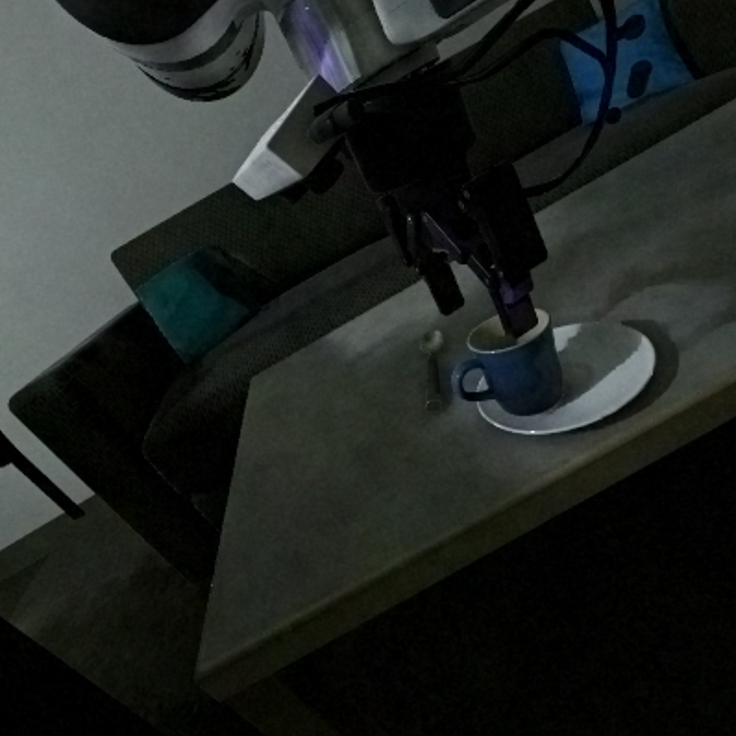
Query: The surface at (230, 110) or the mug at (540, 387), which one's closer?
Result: the mug at (540, 387)
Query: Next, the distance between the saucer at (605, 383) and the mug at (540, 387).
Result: about 55 millimetres
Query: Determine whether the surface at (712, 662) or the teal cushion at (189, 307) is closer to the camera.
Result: the surface at (712, 662)
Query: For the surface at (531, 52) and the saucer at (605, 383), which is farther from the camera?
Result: the surface at (531, 52)
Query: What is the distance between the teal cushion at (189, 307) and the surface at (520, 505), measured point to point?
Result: about 1036 millimetres
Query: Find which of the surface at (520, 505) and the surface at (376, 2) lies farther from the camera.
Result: the surface at (520, 505)
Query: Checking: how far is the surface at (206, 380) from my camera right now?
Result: about 979 millimetres
